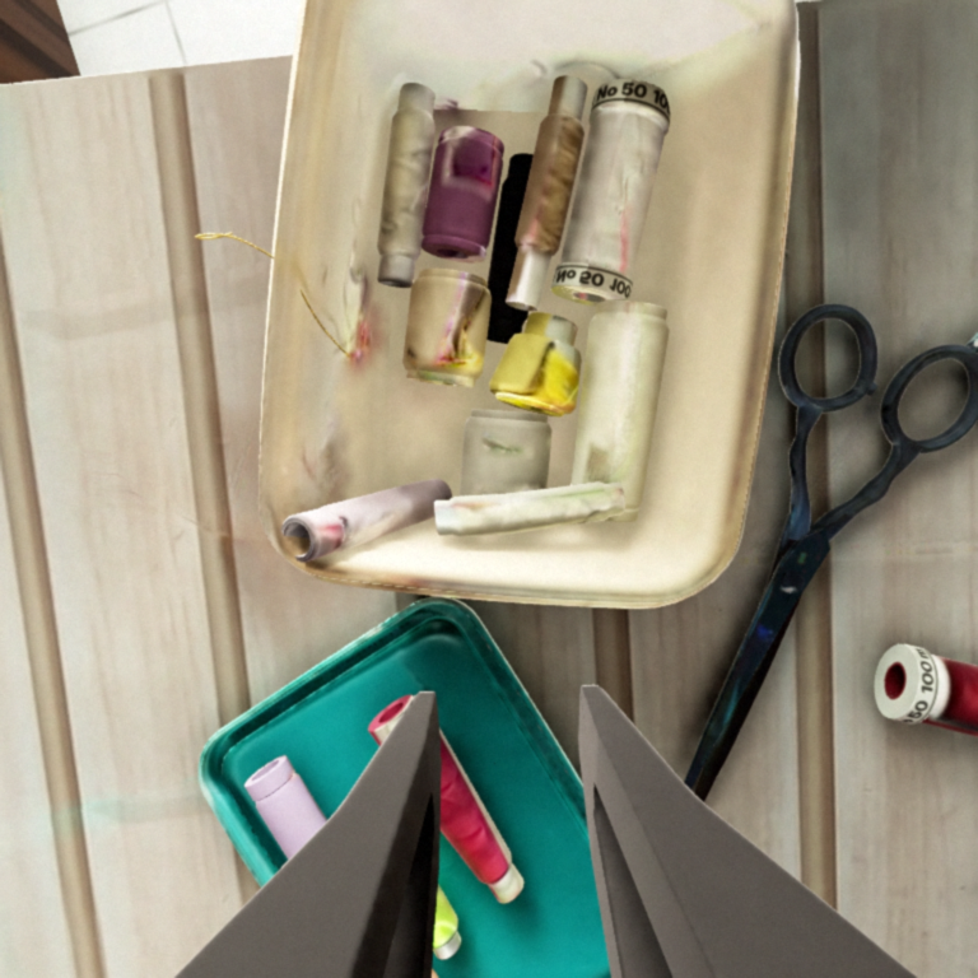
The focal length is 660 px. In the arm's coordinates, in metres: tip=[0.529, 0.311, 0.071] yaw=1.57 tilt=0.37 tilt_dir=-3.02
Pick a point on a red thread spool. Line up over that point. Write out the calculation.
Red thread spool: pixel (907, 675)
Going straight down, the gripper lands at: (514, 590)
Gap right in the picture ~ 0.103 m
Gap up in the picture ~ -0.022 m
Picture right, in the arm's axes = (cos(yaw), sin(yaw)) = (cos(1.57), sin(1.57)) = (0.001, 1.000)
Picture up, in the arm's axes = (-sin(yaw), cos(yaw)) = (-1.000, 0.001)
Move = gap right * picture right + gap up * picture up = 0.103 * (0.001, 1.000) + (-0.022) * (-1.000, 0.001) = (0.022, 0.103) m
New position = tip + move = (0.529, 0.311) + (0.022, 0.103) = (0.551, 0.414) m
Distance to move = sqrt(0.022**2 + 0.103**2) = 0.105 m
Already lined up (within 0.02 m)? 0.105 >= 0.02, so no
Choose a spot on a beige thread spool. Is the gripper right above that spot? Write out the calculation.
Beige thread spool: pixel (445, 324)
Going straight down, the gripper lands at: (514, 590)
Gap right in the picture ~ -0.014 m
Gap up in the picture ~ 0.073 m
Picture right, in the arm's axes = (cos(yaw), sin(yaw)) = (cos(1.57), sin(1.57)) = (0.001, 1.000)
Picture up, in the arm's axes = (-sin(yaw), cos(yaw)) = (-1.000, 0.001)
Move = gap right * picture right + gap up * picture up = -0.014 * (0.001, 1.000) + 0.073 * (-1.000, 0.001) = (-0.073, -0.014) m
New position = tip + move = (0.529, 0.311) + (-0.073, -0.014) = (0.456, 0.297) m
Distance to move = sqrt((-0.073)**2 + (-0.014)**2) = 0.074 m
Lined up (within 0.02 m)? 0.074 >= 0.02, so no
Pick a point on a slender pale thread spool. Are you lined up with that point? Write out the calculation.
Slender pale thread spool: pixel (595, 504)
Going straight down, the gripper lands at: (514, 590)
Gap right in the picture ~ 0.020 m
Gap up in the picture ~ 0.029 m
Picture right, in the arm's axes = (cos(yaw), sin(yaw)) = (cos(1.57), sin(1.57)) = (0.001, 1.000)
Picture up, in the arm's axes = (-sin(yaw), cos(yaw)) = (-1.000, 0.001)
Move = gap right * picture right + gap up * picture up = 0.020 * (0.001, 1.000) + 0.029 * (-1.000, 0.001) = (-0.029, 0.020) m
New position = tip + move = (0.529, 0.311) + (-0.029, 0.020) = (0.500, 0.331) m
Distance to move = sqrt((-0.029)**2 + 0.020**2) = 0.035 m
Lined up (within 0.02 m)? 0.035 >= 0.02, so no
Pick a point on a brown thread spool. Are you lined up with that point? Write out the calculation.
Brown thread spool: pixel (546, 178)
Going straight down, the gripper lands at: (514, 590)
Gap right in the picture ~ 0.011 m
Gap up in the picture ~ 0.106 m
Picture right, in the arm's axes = (cos(yaw), sin(yaw)) = (cos(1.57), sin(1.57)) = (0.001, 1.000)
Picture up, in the arm's axes = (-sin(yaw), cos(yaw)) = (-1.000, 0.001)
Move = gap right * picture right + gap up * picture up = 0.011 * (0.001, 1.000) + 0.106 * (-1.000, 0.001) = (-0.106, 0.011) m
New position = tip + move = (0.529, 0.311) + (-0.106, 0.011) = (0.423, 0.322) m
Distance to move = sqrt((-0.106)**2 + 0.011**2) = 0.107 m
Lined up (within 0.02 m)? 0.107 >= 0.02, so no
